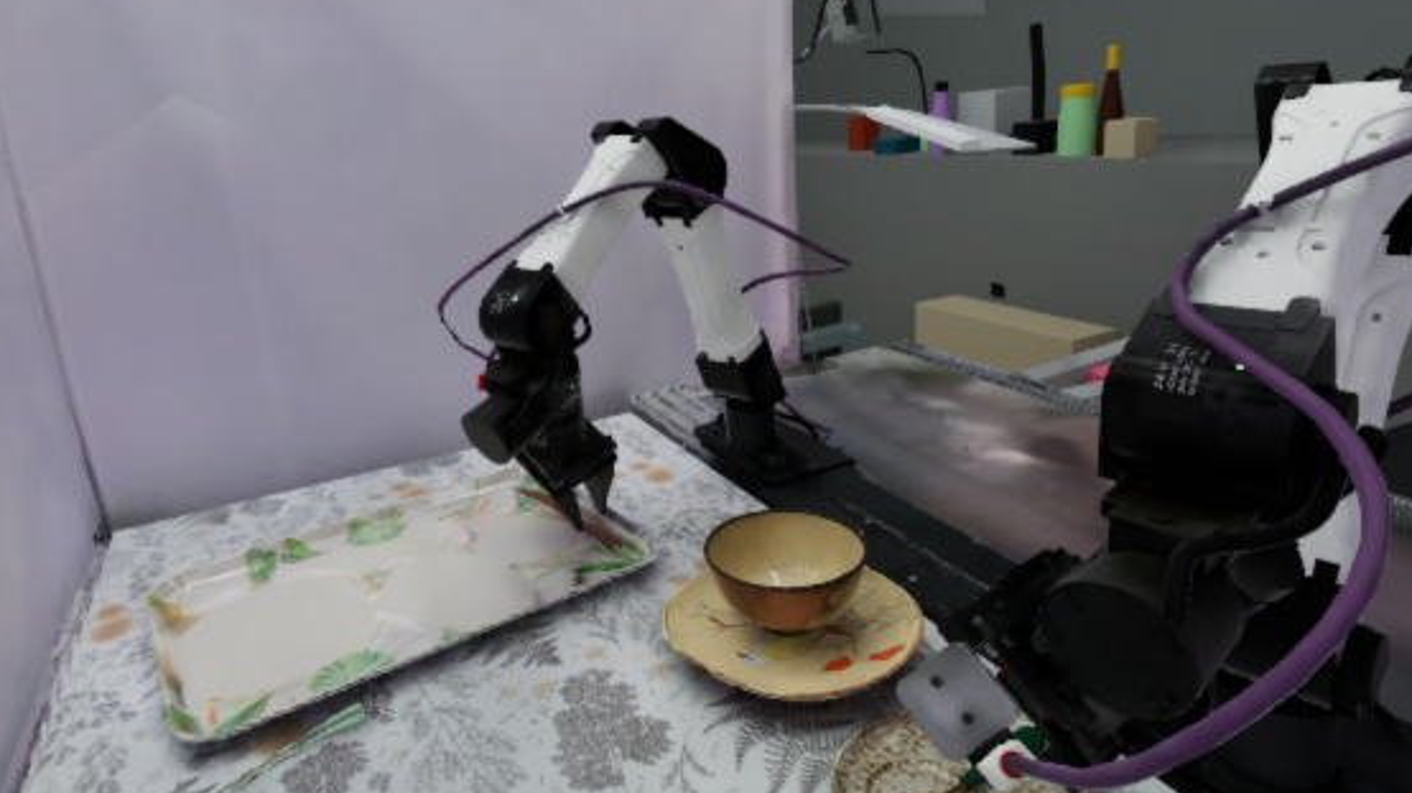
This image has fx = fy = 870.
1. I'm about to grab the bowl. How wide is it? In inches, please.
5 inches
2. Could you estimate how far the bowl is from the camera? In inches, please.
30 inches
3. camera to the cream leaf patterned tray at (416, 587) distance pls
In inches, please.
34 inches
